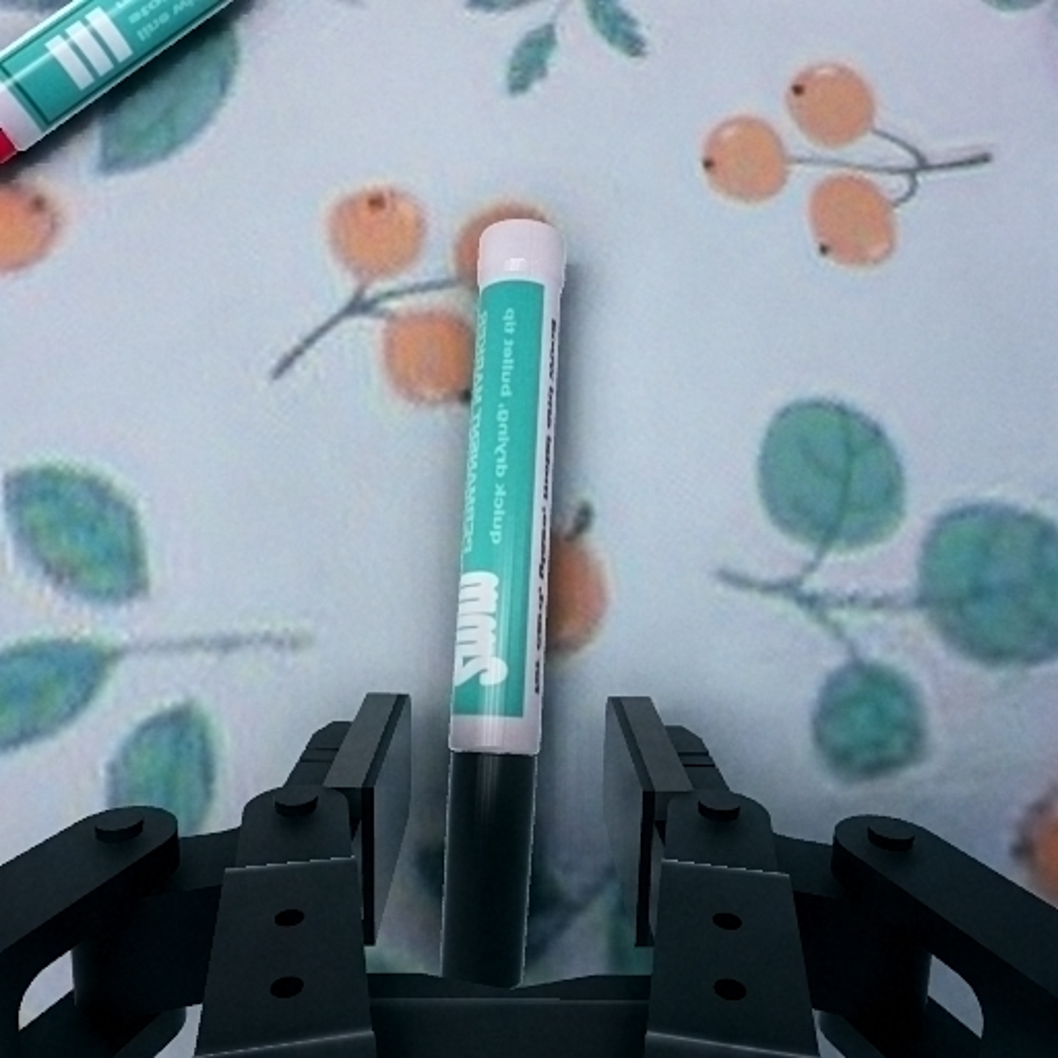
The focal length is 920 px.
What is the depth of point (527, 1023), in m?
0.07
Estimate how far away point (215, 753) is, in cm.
17.0
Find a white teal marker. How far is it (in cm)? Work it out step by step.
Pixel: (503, 494)
Endpoints: (494, 751), (522, 219)
Apparent span = √((522 - 494)² + (751 - 219)²) = 533 px
Actual span ≈ 10.0 cm
Depth = focal length × actual span / apparent span = 920 × 10.0 / 533 = 17.3 cm
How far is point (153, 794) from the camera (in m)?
0.17
